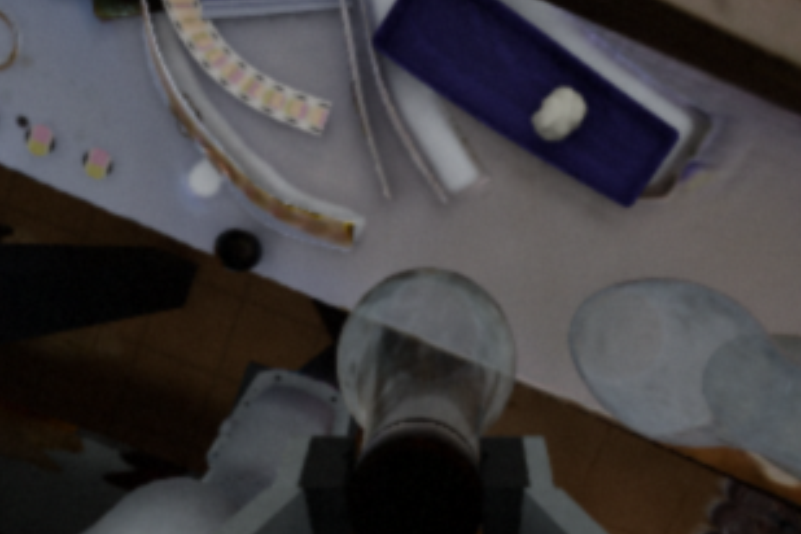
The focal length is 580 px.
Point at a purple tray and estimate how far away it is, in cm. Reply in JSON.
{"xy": [499, 58], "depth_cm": 42.2}
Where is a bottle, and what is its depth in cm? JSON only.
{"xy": [395, 374], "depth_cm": 18.0}
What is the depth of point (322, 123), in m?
0.43
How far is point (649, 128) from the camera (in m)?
0.43
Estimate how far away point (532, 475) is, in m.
0.12
